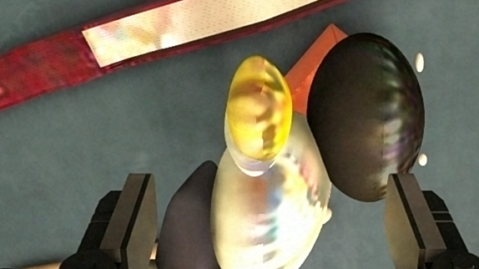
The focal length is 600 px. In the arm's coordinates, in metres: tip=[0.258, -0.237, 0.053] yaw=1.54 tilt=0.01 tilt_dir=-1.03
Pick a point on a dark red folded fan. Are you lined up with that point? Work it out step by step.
Dark red folded fan: pixel (107, 41)
Where the gripper would land: (270, 155)
Gap right in the image ≈ -0.093 m
Gap up in the image ≈ -0.011 m (measured parallel to the ground, though from here the point appears above the landing spot)
Image right, in the arm's axes = (cos(yaw), sin(yaw)) = (cos(1.54), sin(1.54)) = (0.031, 1.000)
Image up, in the arm's axes = (-sin(yaw), cos(yaw)) = (-1.000, 0.031)
Move = gap right * image right + gap up * image up = -0.093 * (0.031, 1.000) + (-0.011) * (-1.000, 0.031) = (0.008, -0.093) m
Goal = tip + move = (0.258, -0.237) + (0.008, -0.093) = (0.266, -0.330) m
Distance to move = sqrt(0.008^2 + (-0.093)^2) = 0.093 m
Lined up (within 0.02 m)? 0.093 >= 0.02, so no
